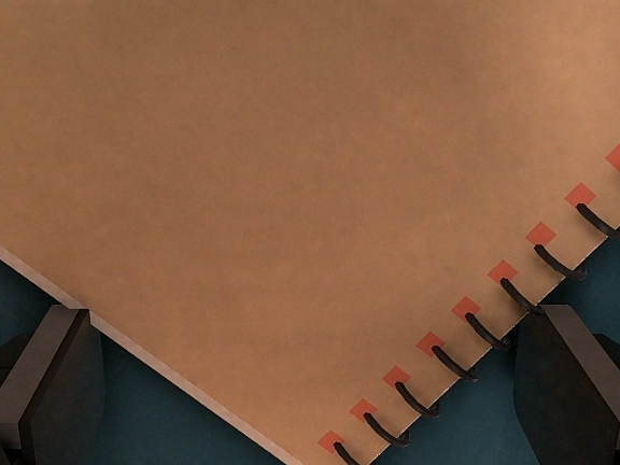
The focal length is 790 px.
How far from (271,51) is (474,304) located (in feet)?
0.174

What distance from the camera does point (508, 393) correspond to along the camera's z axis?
14.9 centimetres

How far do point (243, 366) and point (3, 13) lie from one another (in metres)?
0.067

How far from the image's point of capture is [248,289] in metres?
0.129

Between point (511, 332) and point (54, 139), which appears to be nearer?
point (54, 139)

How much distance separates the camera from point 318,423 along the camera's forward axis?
0.139m

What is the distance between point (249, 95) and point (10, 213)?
4.2cm

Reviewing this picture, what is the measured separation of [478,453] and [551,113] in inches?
2.75

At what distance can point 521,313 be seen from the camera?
132 millimetres

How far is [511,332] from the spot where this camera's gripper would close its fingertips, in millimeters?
37

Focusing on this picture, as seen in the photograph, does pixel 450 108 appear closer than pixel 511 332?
Yes

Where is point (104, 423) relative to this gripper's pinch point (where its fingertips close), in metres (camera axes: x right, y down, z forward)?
(-0.039, 0.016, 0.008)

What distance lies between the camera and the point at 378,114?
0.391ft

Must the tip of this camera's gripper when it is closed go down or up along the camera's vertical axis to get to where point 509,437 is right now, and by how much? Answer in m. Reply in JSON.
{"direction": "down", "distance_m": 0.019}

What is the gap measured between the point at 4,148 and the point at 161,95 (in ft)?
0.085

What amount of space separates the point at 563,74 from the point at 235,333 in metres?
0.066

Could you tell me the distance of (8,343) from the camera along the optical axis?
126mm

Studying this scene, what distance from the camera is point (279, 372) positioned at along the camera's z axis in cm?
13.5

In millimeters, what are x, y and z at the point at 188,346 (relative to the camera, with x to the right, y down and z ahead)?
(-20, 19, 132)

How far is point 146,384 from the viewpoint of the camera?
0.480ft

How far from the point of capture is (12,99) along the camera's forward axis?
11.6 cm

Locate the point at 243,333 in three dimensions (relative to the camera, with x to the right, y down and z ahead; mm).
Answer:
(-11, 17, 132)

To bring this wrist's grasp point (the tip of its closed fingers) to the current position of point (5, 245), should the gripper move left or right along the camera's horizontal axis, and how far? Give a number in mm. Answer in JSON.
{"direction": "left", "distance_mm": 49}

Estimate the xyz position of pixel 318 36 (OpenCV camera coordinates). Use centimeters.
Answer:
(0.1, -2.9, 11.5)
